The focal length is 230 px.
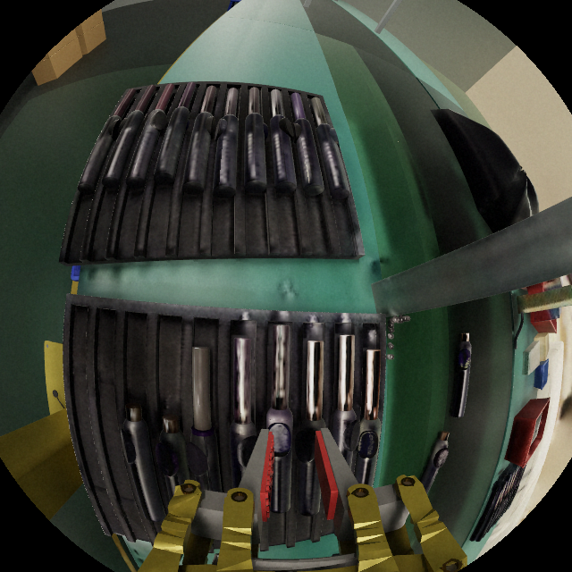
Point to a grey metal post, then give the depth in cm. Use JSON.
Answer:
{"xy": [510, 249], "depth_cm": 11.0}

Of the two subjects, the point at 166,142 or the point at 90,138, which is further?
the point at 90,138

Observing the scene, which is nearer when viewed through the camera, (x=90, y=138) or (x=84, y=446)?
(x=84, y=446)

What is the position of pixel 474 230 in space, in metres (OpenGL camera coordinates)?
(0.454, 0.135, -0.413)

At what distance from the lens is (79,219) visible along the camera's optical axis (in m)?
0.191

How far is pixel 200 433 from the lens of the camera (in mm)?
168

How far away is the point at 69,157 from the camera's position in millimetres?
828

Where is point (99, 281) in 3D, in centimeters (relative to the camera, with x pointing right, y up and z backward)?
(-20.9, 0.5, -19.8)

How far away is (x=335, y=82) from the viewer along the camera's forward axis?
39.7 centimetres

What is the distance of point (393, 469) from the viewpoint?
0.246 m

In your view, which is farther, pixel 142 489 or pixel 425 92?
pixel 425 92

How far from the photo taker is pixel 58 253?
753mm

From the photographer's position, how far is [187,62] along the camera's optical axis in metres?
0.299

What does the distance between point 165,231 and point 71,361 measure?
18.2cm

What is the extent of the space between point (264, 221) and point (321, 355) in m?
0.157

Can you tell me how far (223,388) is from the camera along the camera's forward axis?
19.7 cm

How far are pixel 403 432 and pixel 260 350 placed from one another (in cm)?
25.7

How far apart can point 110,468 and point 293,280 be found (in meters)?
0.316
